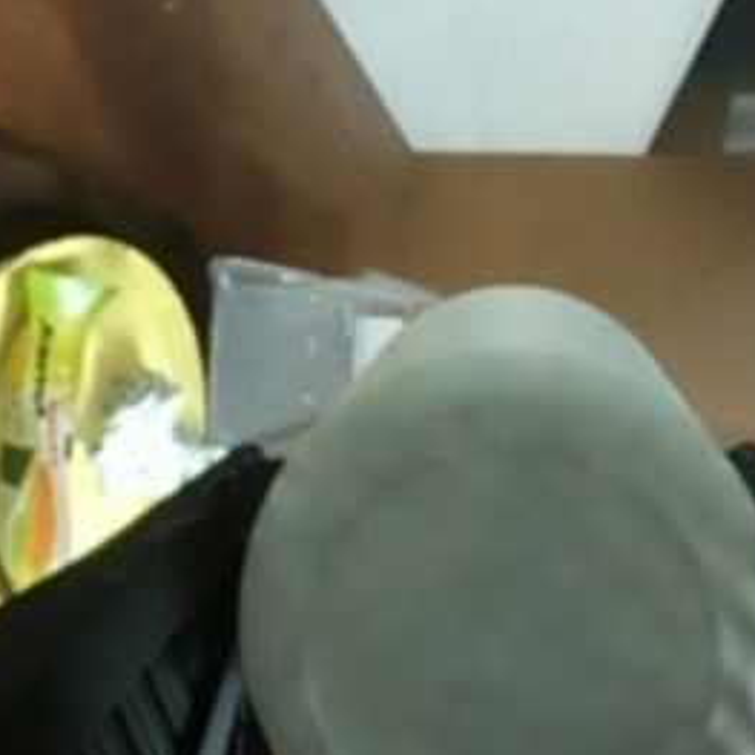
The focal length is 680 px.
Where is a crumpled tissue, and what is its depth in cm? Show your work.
Position in the image: (159, 449)
Endpoints: (89, 470), (177, 410)
Span in pixels = sqrt((177 - 89)**2 + (470 - 410)**2) = 107 px
Physical span ~ 4.7 cm
Distance = focal length * physical span / span in pixels = 680 * 4.7 / 107 = 29.9 cm
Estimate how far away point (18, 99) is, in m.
0.275
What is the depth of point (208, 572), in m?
0.075
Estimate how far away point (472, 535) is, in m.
0.067
